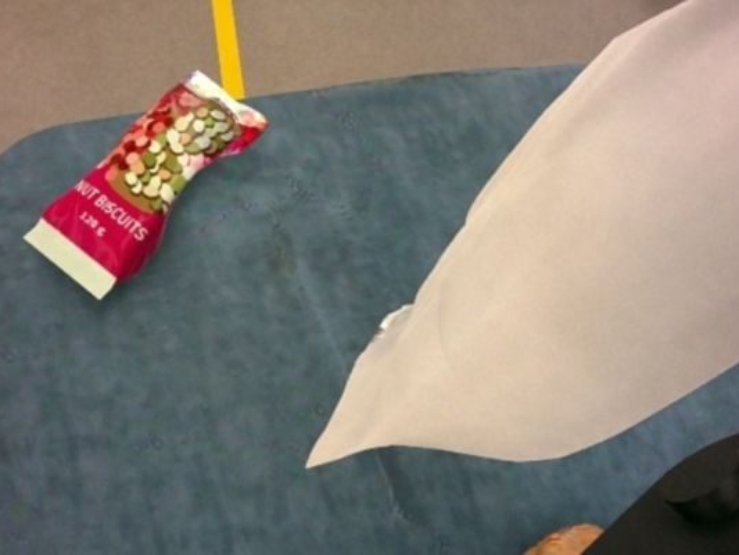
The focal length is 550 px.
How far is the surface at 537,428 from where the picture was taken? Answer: 9.1 centimetres
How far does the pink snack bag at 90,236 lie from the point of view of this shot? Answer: 34.5 centimetres
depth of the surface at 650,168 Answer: 6.9 centimetres
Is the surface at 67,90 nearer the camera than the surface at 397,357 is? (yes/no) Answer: no
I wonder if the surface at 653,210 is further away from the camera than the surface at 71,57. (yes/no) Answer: no
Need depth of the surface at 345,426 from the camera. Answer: 12.7 centimetres
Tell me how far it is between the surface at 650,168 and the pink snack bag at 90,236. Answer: 34.6 centimetres
